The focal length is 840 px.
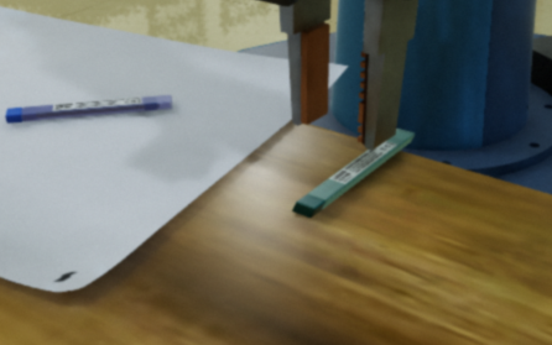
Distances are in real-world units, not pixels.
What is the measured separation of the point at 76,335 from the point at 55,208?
73 mm

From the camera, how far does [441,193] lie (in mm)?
323

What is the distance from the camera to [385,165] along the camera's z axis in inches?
13.55

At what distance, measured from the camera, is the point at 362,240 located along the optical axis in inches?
11.64

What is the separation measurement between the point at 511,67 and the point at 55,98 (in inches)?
17.13

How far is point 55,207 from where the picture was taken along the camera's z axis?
1.027ft

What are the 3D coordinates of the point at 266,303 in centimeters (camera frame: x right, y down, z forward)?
(-0.3, 4.1, 26.5)

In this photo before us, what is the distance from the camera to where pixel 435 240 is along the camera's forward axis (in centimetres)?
29.5

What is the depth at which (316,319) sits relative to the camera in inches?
10.15

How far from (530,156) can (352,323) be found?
1.629 ft

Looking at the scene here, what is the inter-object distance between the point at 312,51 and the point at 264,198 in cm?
5.9

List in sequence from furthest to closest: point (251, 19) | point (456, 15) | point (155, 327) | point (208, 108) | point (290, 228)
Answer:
point (251, 19) > point (456, 15) > point (208, 108) > point (290, 228) > point (155, 327)

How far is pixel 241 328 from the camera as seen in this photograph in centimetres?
25.5

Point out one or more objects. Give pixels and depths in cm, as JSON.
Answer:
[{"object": "green lead refill tube", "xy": [355, 170], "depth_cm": 32.9}, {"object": "blue lead refill tube", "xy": [145, 104], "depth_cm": 38.4}]

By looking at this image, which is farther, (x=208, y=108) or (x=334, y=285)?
(x=208, y=108)

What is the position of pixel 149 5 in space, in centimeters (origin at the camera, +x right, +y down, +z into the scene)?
(-30.8, -40.5, 200.8)

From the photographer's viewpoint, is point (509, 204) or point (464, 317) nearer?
point (464, 317)

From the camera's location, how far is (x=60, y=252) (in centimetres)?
28.6
